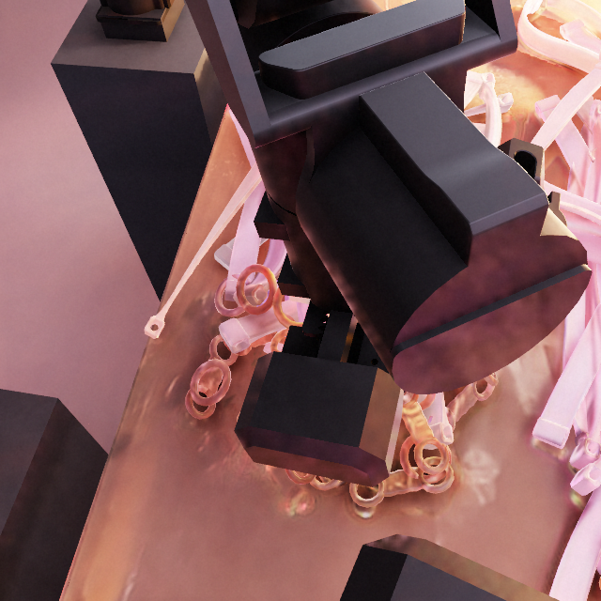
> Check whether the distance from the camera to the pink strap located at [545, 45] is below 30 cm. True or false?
false
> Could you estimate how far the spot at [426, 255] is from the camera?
~15.3 cm
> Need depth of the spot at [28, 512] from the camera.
~41.8 cm
